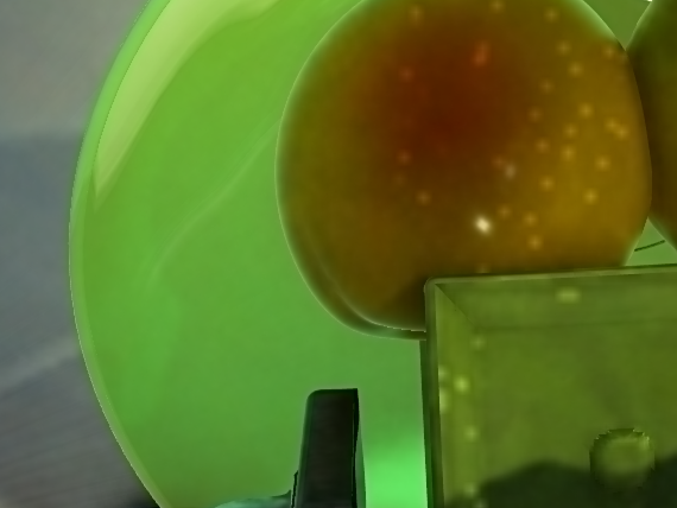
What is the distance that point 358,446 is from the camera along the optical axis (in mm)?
143

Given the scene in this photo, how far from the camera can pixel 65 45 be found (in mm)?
227

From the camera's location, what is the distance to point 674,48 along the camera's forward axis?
16.8 centimetres

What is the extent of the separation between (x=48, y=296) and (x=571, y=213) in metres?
0.138

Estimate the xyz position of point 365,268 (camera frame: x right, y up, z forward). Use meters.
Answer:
(0.004, -0.002, 0.171)

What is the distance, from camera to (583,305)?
0.162 m

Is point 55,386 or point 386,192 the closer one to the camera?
point 386,192

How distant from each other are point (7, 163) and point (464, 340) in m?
0.122

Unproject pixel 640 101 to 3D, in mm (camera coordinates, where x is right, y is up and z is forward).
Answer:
(46, 23, 174)

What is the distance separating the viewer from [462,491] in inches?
6.22

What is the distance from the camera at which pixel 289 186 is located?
0.179m

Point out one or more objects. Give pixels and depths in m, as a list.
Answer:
- yellow-green toy block (632, 471): 0.157 m
- peach (470, 67): 0.161 m

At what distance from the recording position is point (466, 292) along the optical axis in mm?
162

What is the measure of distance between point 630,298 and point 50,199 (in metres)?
0.133

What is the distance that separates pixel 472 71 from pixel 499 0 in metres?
0.014

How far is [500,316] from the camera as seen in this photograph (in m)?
0.163
